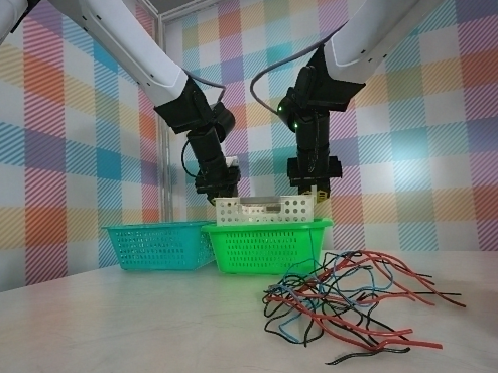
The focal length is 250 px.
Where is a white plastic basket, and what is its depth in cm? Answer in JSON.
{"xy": [308, 208], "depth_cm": 46.4}
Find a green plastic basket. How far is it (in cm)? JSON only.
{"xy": [244, 260], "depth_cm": 47.6}
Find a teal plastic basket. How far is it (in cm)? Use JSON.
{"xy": [188, 233], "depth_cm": 52.0}
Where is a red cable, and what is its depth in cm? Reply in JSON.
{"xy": [404, 331], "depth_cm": 20.2}
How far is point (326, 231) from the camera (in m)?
0.770
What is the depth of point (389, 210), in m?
0.711
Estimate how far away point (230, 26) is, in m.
0.903
